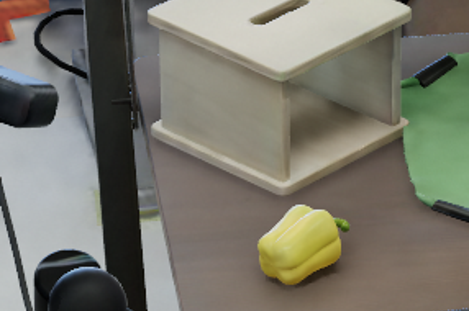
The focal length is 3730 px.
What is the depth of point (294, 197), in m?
2.870
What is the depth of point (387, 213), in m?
2.849
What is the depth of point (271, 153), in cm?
286.7
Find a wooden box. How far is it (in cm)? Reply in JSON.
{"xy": [305, 100], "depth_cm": 299.3}
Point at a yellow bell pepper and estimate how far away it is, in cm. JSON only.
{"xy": [287, 239], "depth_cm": 273.8}
